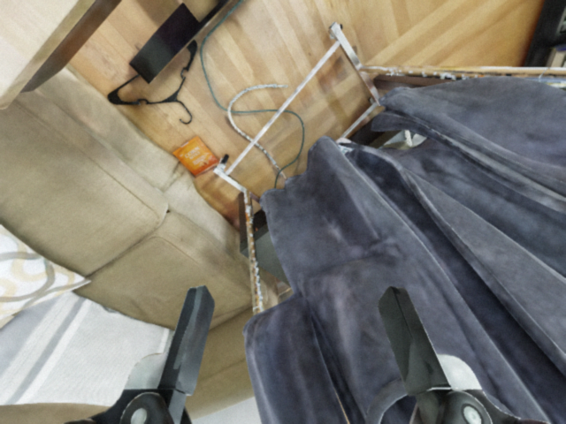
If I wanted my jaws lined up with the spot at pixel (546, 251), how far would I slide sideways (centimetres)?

right by 27.4

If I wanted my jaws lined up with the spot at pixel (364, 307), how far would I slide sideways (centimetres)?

right by 6.2

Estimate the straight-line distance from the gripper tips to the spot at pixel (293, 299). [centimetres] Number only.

18.8

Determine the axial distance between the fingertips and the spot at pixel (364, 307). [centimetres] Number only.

1.2

